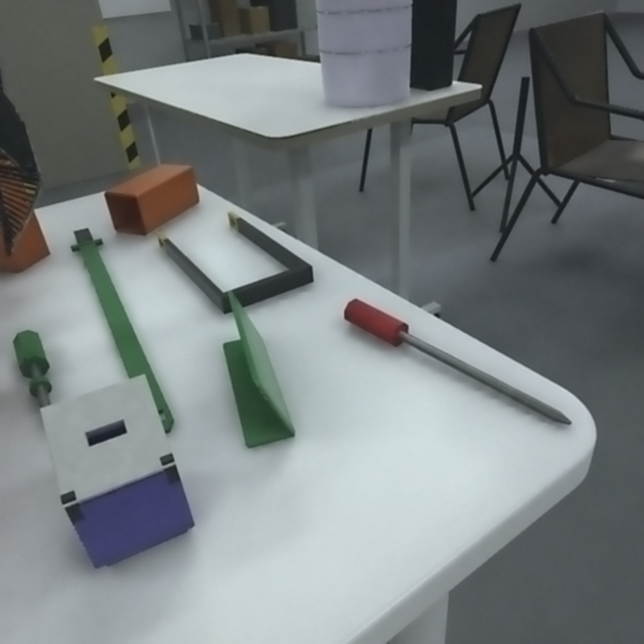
depth from camera for the small box at (101, 489)
Reply in plain English.
Answer: The z-distance from the camera to the small box at (101, 489) is 20.5 cm.
depth from camera for the liner at (159, 205)
Reply in plain English.
Answer: The z-distance from the camera to the liner at (159, 205) is 53.6 cm.
depth from camera for the chair at (573, 63)
Reply in plain English.
Answer: The z-distance from the camera to the chair at (573, 63) is 178.0 cm.
depth from camera for point (245, 416)
Reply in plain English.
Answer: The z-distance from the camera to point (245, 416) is 29.8 cm.
